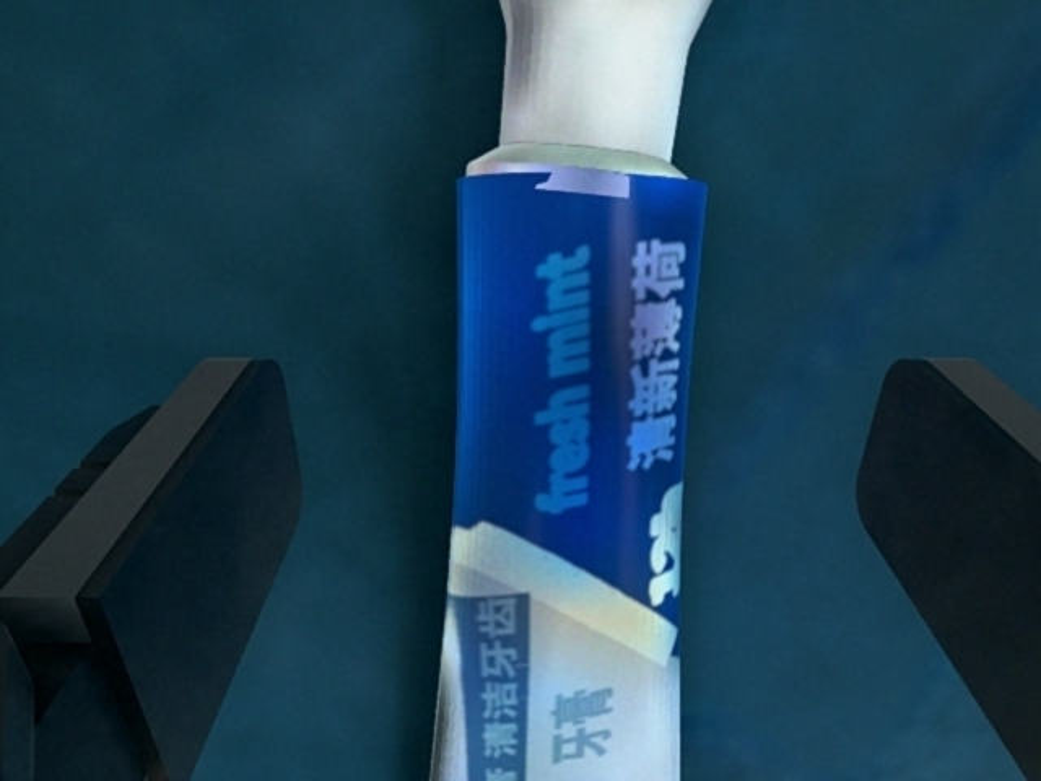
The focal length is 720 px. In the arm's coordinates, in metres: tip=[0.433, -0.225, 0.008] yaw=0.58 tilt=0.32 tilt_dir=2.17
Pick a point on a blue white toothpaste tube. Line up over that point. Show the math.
Blue white toothpaste tube: at (602, 329)
Going straight down, the gripper lands at: (572, 401)
Error right in the picture ≈ 0.004 m
Error up in the picture ≈ 0.010 m
Picture right, in the arm's axes = (cos(yaw), sin(yaw)) = (cos(0.58), sin(0.58)) = (0.836, 0.548)
Picture up, in the arm's axes = (-sin(yaw), cos(yaw)) = (-0.548, 0.836)
Move = error right × picture right + error up × picture up = 0.004 × (0.836, 0.548) + 0.010 × (-0.548, 0.836) = (-0.002, 0.011) m
Target = tip + move = (0.433, -0.225) + (-0.002, 0.011) = (0.431, -0.214) m
Distance to move = √((-0.002)² + 0.011²) = 0.011 m
Lined up to begin with (within 0.02 m)? 0.011 < 0.02, so yes
